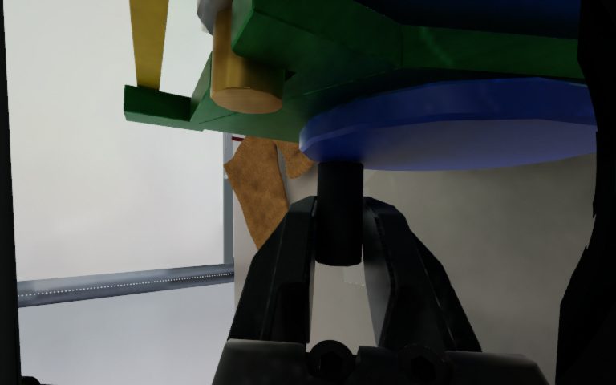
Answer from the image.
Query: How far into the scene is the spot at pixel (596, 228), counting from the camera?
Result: 1.2 cm
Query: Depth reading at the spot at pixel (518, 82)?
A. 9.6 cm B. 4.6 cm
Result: B.
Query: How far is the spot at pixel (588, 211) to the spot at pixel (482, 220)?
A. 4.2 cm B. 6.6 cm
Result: A.
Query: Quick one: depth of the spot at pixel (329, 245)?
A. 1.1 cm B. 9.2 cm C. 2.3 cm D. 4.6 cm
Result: B.
